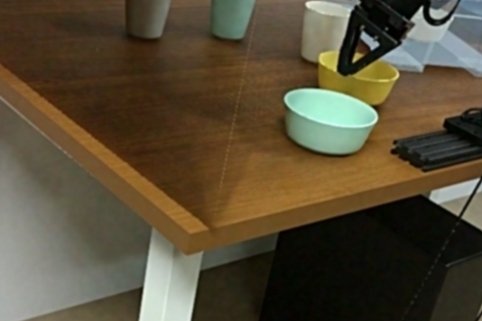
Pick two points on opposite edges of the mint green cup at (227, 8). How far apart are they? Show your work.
True span ≈ 6.5 cm
Opposite edges: (211, 6), (250, 12)
Span in pixels = √((250 - 211)² + (12 - 6)²) = 39 px
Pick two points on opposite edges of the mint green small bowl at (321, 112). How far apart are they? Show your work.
True span ≈ 10.6 cm
Opposite edges: (285, 111), (369, 132)
Span in pixels = √((369 - 285)² + (132 - 111)²) = 87 px
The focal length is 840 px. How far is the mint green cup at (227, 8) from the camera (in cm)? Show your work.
Depth = focal length · true span / span in pixels = 840 · 6.5 / 39 = 140.0 cm
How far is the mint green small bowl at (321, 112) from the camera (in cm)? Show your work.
Depth = focal length · true span / span in pixels = 840 · 10.6 / 87 = 102.3 cm
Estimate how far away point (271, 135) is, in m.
1.070
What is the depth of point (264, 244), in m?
2.268
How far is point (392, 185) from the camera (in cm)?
100.7
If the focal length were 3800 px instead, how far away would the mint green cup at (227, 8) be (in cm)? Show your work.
Depth = focal length · true span / span in pixels = 3800 · 6.5 / 39 = 633.3 cm
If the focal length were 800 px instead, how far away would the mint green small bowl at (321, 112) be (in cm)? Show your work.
Depth = focal length · true span / span in pixels = 800 · 10.6 / 87 = 97.5 cm
